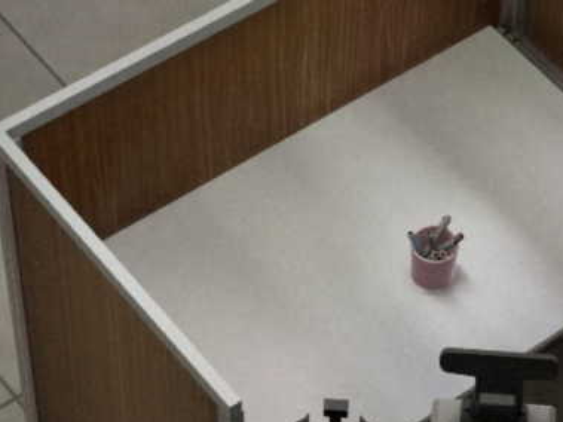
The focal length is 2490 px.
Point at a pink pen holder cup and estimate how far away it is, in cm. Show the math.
Location: (430, 280)
Edges: (410, 265), (454, 267)
Size in pixels = sqrt((454 - 410)**2 + (267 - 265)**2) = 44 px
Real size ~ 8.5 cm
Distance from the camera = focal length * real size / size in pixels = 2490 * 8.5 / 44 = 481.0 cm
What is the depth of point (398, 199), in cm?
495.4
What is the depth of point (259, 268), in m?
4.842
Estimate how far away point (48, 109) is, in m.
4.480
